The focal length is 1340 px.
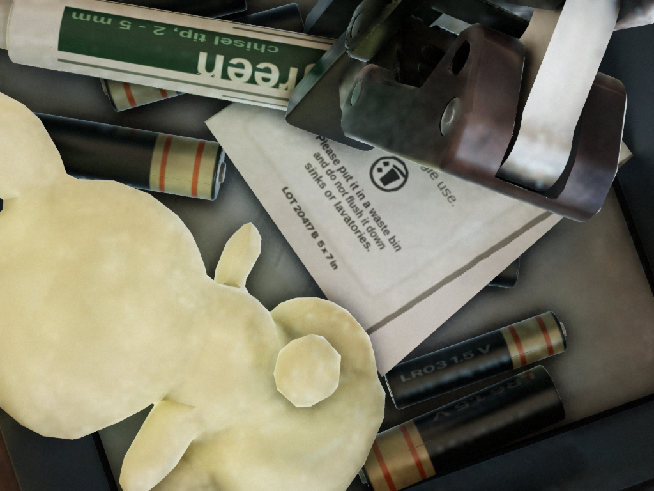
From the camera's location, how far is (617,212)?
1.074 ft

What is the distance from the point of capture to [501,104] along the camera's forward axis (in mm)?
197

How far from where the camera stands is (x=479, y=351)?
315 mm

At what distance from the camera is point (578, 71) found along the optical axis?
19.9 cm

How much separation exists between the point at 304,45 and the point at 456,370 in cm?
8.4

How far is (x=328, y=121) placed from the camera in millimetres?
293

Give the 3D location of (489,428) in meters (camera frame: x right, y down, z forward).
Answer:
(0.038, 0.042, 0.310)

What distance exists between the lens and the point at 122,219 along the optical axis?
28.0 centimetres

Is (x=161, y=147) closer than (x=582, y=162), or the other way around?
(x=582, y=162)

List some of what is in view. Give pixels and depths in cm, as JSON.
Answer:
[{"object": "battery", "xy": [408, 386], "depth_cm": 31.4}]

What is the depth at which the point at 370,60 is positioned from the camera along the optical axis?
26.2 cm

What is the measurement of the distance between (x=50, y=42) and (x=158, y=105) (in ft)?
0.134

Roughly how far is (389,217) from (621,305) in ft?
0.203

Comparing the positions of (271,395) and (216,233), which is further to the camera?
(216,233)

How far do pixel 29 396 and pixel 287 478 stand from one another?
0.056 meters

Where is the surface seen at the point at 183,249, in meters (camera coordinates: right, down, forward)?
(-0.031, 0.001, 0.285)

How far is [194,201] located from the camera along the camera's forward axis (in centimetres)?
32.7
